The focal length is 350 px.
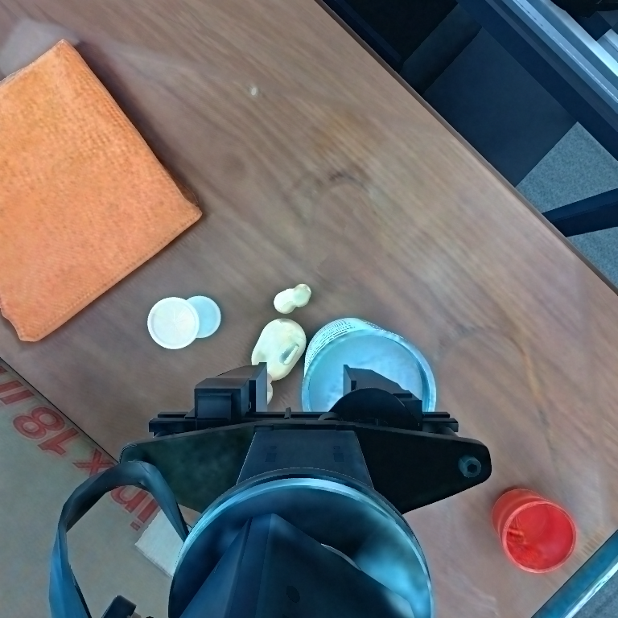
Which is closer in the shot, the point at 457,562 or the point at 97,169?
the point at 97,169

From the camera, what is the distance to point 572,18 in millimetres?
242

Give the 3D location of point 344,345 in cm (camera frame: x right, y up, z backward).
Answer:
(1.8, -1.9, -18.0)

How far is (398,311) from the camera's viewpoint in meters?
0.248

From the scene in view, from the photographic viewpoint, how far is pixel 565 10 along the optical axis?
23.4 centimetres

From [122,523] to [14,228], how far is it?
207 millimetres

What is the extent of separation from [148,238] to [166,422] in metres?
0.163

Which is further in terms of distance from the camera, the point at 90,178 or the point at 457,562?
the point at 457,562

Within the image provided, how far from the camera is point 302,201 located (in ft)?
0.800

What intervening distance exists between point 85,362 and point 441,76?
2.884 ft

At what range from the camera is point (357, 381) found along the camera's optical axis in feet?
0.430

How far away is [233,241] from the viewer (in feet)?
0.805

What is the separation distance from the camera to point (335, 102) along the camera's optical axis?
0.240 meters

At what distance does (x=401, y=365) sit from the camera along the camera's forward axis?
0.181 m

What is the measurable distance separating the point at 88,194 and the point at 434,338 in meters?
0.255

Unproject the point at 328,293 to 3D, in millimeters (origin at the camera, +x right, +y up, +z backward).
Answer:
(14, 11, -247)

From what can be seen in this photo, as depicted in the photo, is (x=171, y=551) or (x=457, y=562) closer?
(x=171, y=551)
